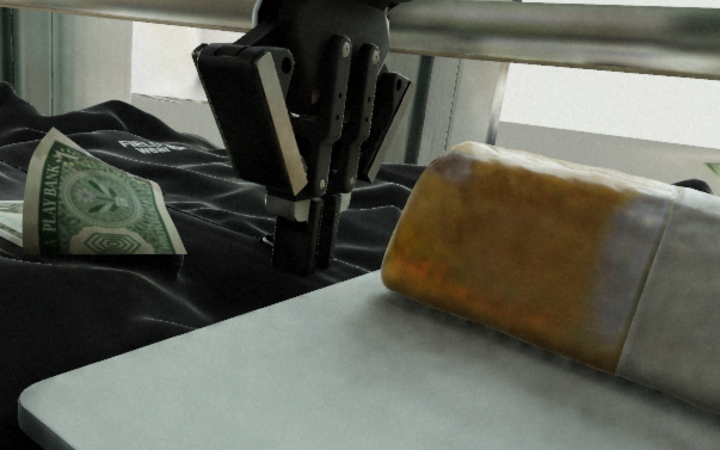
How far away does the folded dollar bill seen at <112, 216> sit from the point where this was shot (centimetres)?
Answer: approx. 23.5 cm
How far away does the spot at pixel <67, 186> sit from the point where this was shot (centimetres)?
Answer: approx. 22.6 cm
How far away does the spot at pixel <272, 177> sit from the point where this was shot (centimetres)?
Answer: approx. 22.6 cm
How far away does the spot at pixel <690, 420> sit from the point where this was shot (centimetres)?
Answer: approx. 16.2 cm
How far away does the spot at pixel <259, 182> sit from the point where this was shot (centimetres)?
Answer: approx. 23.2 cm
